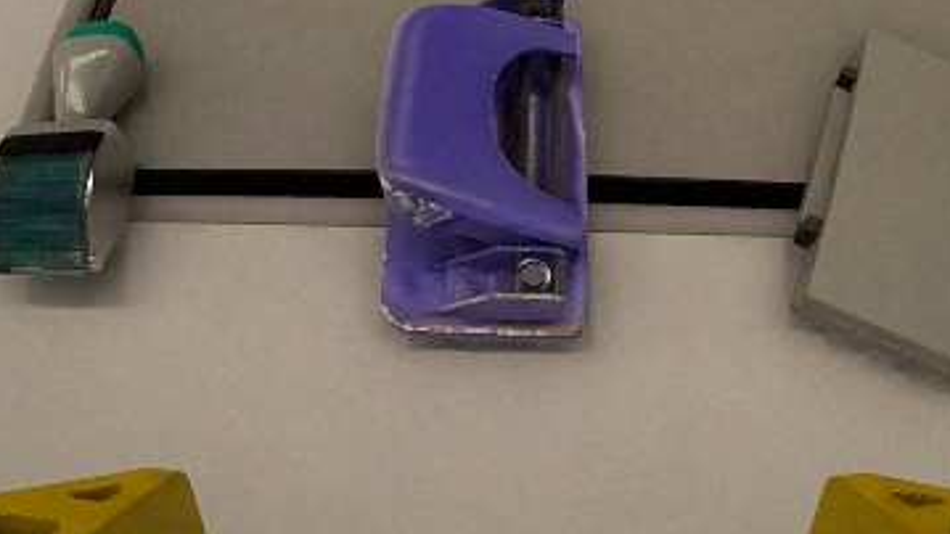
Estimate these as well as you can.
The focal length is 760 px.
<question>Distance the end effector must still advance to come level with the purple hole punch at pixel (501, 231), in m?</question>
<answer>0.083 m</answer>
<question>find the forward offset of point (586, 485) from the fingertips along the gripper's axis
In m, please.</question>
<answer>0.063 m</answer>
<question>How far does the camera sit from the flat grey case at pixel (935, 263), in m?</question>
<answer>0.176 m</answer>
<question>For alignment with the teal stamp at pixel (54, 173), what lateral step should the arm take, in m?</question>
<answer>0.117 m left</answer>
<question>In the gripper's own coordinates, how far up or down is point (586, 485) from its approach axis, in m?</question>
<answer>0.052 m down</answer>
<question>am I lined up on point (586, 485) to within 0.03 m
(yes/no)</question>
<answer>No</answer>
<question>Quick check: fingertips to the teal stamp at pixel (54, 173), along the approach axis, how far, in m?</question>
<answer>0.094 m</answer>
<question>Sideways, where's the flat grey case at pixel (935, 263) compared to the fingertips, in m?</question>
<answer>0.112 m right</answer>
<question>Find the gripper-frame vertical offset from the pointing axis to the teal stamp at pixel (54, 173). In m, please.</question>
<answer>0.015 m up</answer>
